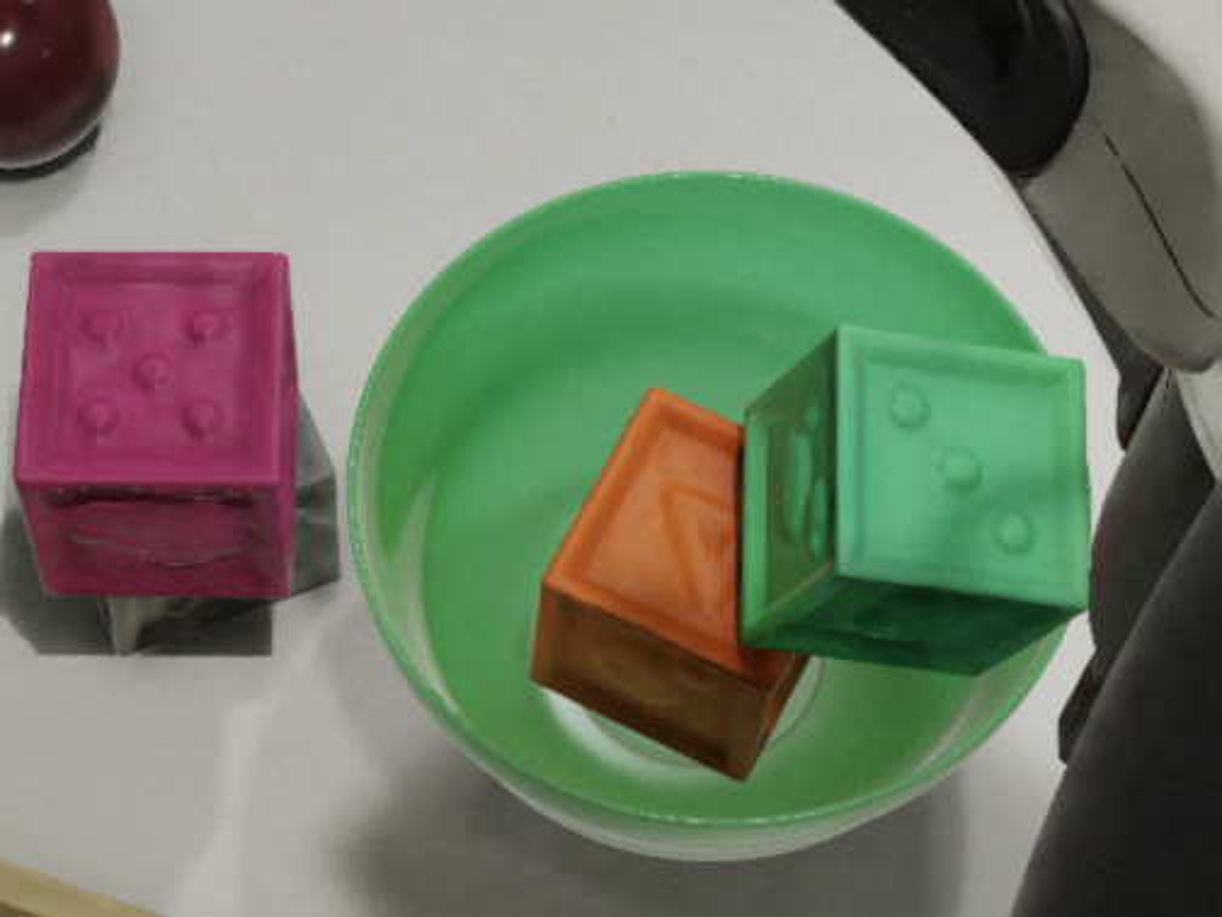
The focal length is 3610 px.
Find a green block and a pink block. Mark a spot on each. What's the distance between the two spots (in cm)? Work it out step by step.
Green block: pixel (929, 462), depth ≈ 71.8 cm
Pink block: pixel (146, 469), depth ≈ 72.1 cm
Offset in the image plane ≈ 15.6 cm
Depth offset = 72.1 - 71.8 = 0.3 cm
Distance = √(offset in the image plane² + depth offset²) = √(15.6² + 0.3²) = 15.6 cm
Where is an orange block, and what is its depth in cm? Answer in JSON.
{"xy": [612, 644], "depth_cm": 77.3}
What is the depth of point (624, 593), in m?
0.76
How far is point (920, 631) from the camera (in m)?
0.74
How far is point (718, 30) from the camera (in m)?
0.89
